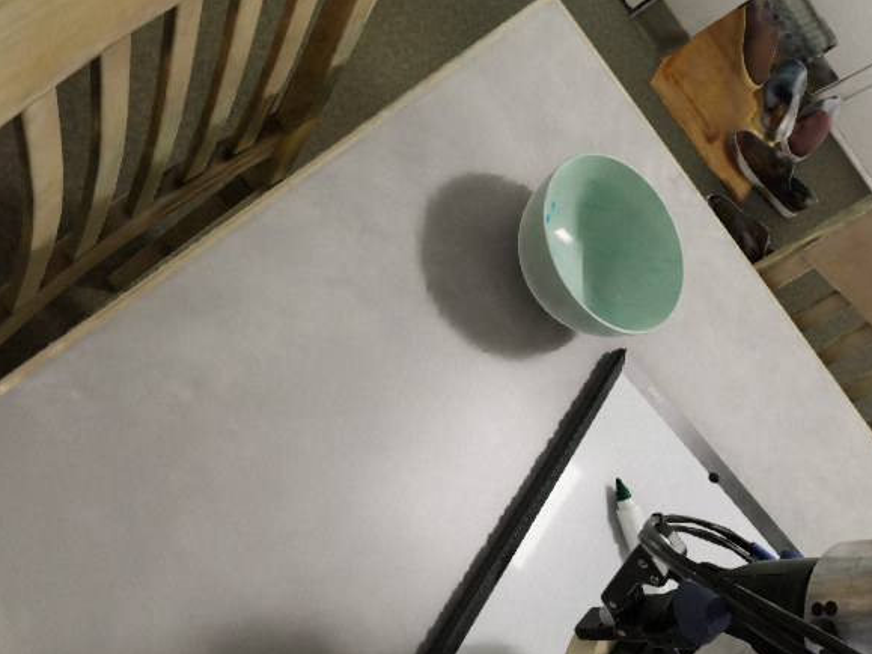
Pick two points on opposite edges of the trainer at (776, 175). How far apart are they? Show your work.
Physical size ≈ 27.6 cm
Edge pixels: (735, 132), (807, 208)
Size in the image = √((807 - 735)² + (208 - 132)²) = 105 px
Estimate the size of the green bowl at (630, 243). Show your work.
Physical size ≈ 15.1 cm
Edge pixels: (601, 152), (601, 337)
Size in the image = 337 - 152 = 185 px
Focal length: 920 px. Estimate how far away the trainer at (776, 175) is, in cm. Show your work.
Distance = focal length × physical size / size in the image = 920 × 27.6 / 105 = 241.8 cm
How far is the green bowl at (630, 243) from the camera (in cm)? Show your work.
Distance = focal length × physical size / size in the image = 920 × 15.1 / 185 = 75.1 cm
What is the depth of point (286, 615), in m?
0.535
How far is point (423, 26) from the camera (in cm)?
182.2
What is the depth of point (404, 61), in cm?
175.8
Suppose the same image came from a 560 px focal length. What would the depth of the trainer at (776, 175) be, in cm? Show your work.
Distance = focal length × physical size / size in the image = 560 × 27.6 / 105 = 147.2 cm
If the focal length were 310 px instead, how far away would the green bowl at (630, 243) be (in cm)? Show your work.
Distance = focal length × physical size / size in the image = 310 × 15.1 / 185 = 25.3 cm
